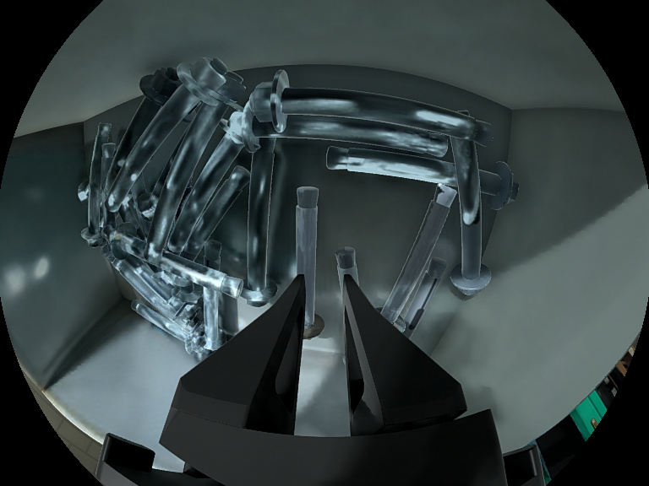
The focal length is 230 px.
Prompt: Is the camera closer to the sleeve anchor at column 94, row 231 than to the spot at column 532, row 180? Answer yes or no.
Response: No

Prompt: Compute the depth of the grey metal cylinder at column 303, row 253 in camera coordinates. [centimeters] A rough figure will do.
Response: Roughly 10 centimeters

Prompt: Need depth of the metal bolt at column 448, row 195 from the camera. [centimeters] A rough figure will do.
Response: Roughly 9 centimeters

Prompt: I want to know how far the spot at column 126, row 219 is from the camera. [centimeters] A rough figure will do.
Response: Roughly 10 centimeters

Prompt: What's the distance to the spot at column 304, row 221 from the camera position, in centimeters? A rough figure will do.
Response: Roughly 10 centimeters

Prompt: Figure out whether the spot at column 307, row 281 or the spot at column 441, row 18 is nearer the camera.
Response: The spot at column 441, row 18

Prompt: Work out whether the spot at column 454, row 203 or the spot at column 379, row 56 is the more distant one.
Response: The spot at column 454, row 203

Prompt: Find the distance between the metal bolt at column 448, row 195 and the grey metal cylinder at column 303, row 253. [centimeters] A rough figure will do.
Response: Roughly 7 centimeters

